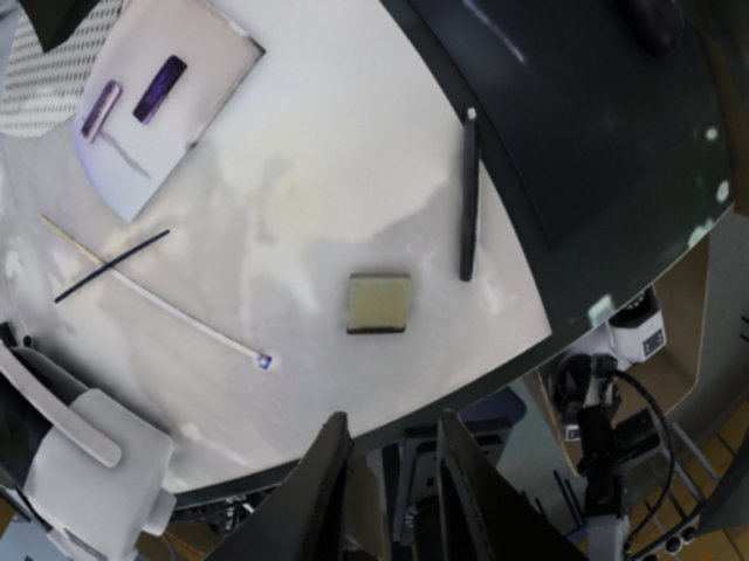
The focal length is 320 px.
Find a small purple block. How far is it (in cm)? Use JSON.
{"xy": [103, 109], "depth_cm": 11.8}
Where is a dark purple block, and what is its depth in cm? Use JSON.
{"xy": [170, 68], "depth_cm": 11.6}
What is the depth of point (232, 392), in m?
0.205
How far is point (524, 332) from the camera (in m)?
0.196
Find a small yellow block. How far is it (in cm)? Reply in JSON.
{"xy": [382, 311], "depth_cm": 17.6}
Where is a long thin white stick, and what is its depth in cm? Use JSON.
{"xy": [122, 277], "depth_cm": 16.6}
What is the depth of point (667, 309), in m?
0.525
